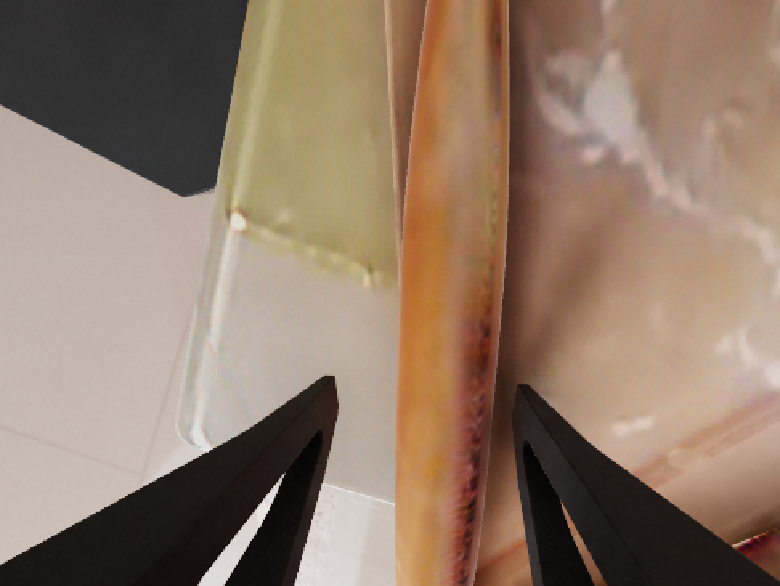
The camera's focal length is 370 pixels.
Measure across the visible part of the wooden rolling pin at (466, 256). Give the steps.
Physical span ~ 2.3 cm
Endpoints: (401, 252), (505, 259)
Span in the image = sqrt((505 - 401)**2 + (259 - 252)**2) = 104 px
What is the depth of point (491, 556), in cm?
14.0
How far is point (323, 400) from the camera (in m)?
0.095
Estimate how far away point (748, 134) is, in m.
0.091
